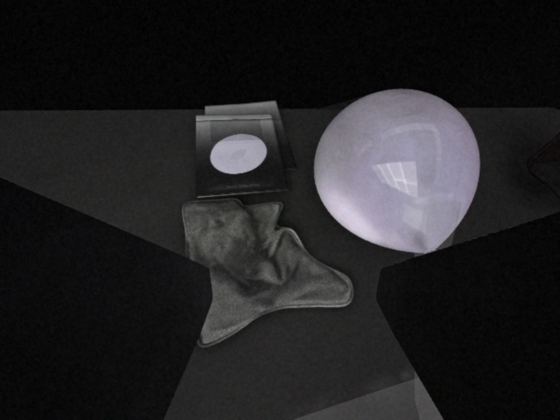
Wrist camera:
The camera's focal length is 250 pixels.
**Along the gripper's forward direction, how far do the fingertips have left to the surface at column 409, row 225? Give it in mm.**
142 millimetres

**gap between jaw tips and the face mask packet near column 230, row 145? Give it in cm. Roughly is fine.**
34 centimetres

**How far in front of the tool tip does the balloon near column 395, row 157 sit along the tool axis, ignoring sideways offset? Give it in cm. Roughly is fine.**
15 centimetres

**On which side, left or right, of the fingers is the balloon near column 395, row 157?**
right

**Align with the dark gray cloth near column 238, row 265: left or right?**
left

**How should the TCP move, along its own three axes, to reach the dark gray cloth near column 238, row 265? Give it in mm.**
left: 52 millimetres, down: 115 millimetres, forward: 178 millimetres

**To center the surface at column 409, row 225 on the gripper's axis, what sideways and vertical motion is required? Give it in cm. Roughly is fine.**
right: 11 centimetres, down: 5 centimetres

